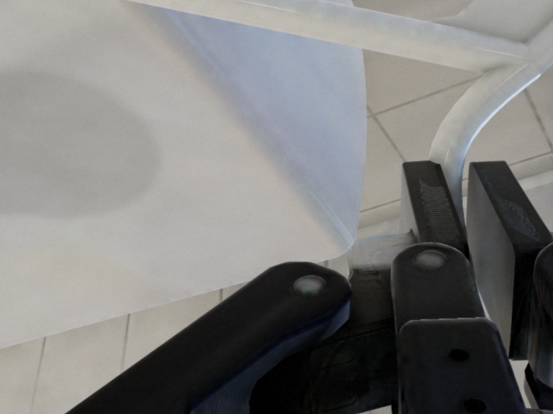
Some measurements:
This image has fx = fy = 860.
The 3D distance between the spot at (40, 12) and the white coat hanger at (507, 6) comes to 0.197 m.
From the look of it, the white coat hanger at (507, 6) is 0.165 m from the camera.
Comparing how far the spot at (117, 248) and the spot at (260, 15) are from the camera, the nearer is the spot at (260, 15).
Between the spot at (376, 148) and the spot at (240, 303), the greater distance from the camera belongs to the spot at (376, 148).
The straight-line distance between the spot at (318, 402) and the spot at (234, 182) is 0.274 m.
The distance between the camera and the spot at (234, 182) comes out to 0.393 m.
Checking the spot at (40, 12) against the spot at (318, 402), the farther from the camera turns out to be the spot at (40, 12).
